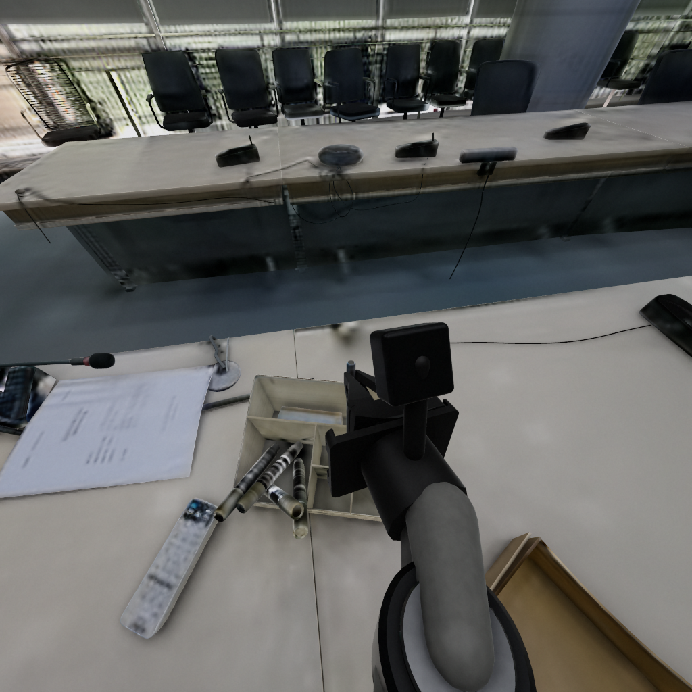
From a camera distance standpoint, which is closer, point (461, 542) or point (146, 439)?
point (461, 542)

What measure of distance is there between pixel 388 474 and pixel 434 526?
0.136 ft

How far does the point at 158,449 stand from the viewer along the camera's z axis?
44.5 cm

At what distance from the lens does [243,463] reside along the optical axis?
38.1cm

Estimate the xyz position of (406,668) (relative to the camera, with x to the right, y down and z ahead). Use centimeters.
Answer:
(2.2, 11.7, 9.6)

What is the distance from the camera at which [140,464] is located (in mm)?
433

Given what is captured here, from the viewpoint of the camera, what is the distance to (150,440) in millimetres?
453

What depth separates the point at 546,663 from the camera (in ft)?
0.980

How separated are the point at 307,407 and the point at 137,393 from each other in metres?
0.337

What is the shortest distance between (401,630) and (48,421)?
25.95 inches

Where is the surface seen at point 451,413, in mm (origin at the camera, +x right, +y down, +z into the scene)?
(79, 50, 197)

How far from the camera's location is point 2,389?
0.482 m

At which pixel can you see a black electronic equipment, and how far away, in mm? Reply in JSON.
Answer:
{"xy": [418, 150], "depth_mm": 1316}

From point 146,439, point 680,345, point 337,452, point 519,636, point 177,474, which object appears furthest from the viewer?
point 680,345

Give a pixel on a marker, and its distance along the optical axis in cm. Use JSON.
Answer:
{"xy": [299, 473], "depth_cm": 38.9}

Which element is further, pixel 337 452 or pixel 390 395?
pixel 337 452

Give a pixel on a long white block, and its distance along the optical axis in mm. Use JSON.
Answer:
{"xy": [154, 587], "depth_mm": 326}

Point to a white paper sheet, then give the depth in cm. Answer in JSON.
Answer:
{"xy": [134, 448], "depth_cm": 44.6}

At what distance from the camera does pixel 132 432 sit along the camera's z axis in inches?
18.18

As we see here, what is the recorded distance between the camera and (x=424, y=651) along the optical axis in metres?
0.098

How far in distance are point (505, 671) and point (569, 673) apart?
0.372 meters
